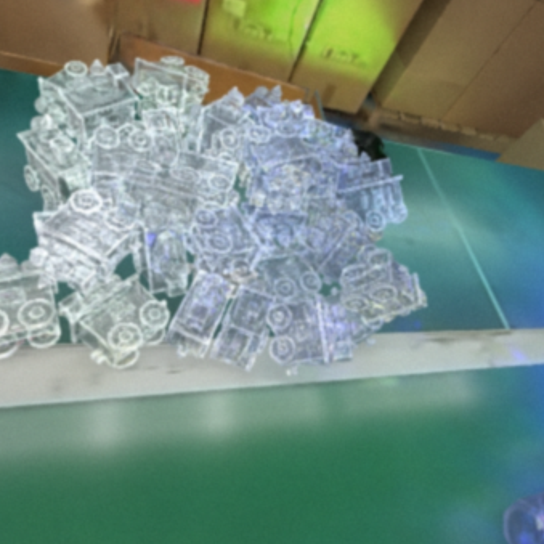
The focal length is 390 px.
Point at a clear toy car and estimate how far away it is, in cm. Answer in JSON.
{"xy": [199, 321], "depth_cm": 25.8}
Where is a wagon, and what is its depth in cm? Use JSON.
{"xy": [61, 172], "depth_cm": 29.9}
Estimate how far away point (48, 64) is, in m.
0.870
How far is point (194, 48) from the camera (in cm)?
143.7
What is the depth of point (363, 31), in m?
1.479
